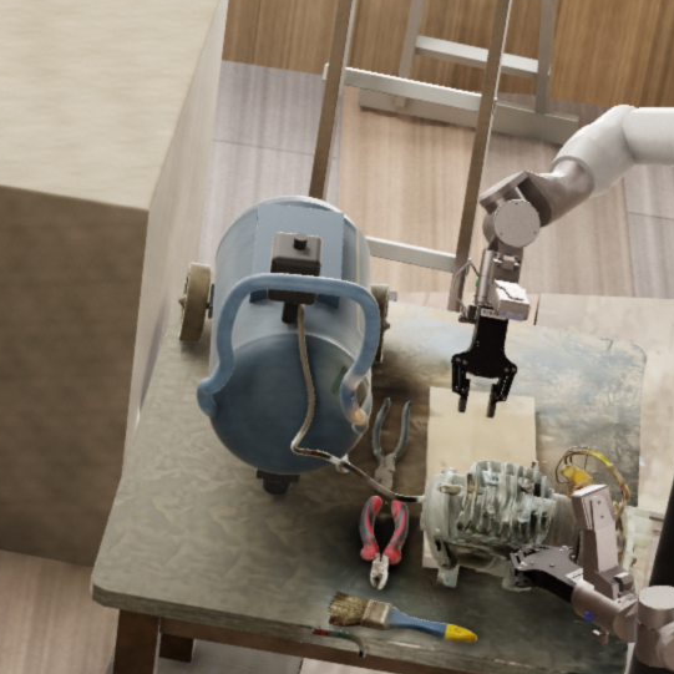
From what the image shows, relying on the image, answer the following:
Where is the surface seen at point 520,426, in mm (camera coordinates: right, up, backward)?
(263, -129, -4353)

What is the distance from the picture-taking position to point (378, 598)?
402.8 centimetres

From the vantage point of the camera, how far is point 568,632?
4019 mm

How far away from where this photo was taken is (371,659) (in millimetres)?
4062

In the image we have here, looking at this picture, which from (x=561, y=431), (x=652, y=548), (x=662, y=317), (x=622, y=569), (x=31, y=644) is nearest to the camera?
(x=622, y=569)

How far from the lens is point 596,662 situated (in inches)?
156.53

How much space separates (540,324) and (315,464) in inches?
72.44

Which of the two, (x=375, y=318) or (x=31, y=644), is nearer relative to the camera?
(x=375, y=318)

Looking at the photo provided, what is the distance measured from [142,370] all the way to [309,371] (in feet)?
3.673

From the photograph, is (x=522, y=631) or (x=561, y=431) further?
(x=561, y=431)

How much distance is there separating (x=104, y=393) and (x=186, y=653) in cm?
44.4

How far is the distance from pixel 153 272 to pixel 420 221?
130.5 cm

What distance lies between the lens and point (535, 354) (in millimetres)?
4544

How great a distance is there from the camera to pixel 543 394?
14.637ft

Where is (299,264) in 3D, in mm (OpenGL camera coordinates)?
(-49, 94, -3944)

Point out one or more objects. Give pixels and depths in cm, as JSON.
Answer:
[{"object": "pliers", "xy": [385, 467], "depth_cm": 424.7}, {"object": "blue air compressor", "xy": [314, 369], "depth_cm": 398.7}]

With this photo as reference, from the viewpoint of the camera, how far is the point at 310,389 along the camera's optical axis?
3.973 metres

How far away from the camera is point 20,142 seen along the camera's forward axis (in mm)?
4823
